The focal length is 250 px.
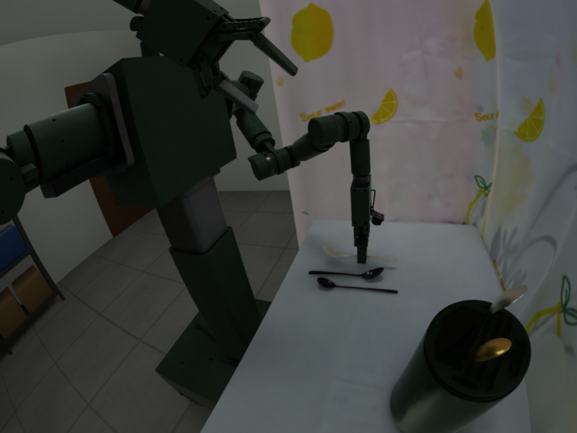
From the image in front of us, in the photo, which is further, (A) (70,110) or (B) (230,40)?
(A) (70,110)

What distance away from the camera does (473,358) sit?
17.1cm

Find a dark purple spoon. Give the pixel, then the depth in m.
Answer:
(327, 284), 0.618 m

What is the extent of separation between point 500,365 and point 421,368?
9.6 centimetres

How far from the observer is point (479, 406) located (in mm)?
152

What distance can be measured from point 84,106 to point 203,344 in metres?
0.983

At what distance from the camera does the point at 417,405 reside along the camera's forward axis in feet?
0.741

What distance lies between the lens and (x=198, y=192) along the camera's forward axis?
0.562 m

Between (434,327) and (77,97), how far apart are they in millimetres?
689

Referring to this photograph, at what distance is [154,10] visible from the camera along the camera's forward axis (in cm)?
21.1

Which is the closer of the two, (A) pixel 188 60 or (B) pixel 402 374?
(A) pixel 188 60

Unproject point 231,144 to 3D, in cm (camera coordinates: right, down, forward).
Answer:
(-15.2, -19.2, 63.9)

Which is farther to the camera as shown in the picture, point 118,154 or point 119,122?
point 118,154

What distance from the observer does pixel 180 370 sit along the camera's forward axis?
82.6 centimetres

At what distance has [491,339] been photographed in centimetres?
20.1

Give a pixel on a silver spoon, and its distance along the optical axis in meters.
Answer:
(502,300), 0.196 meters

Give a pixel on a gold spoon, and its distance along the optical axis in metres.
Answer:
(497, 349), 0.148 metres

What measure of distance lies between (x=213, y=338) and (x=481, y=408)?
1.017 m

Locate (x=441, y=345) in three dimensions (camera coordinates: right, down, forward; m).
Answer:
(0.245, 0.207, 0.315)

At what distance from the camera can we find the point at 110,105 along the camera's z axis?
30.5cm
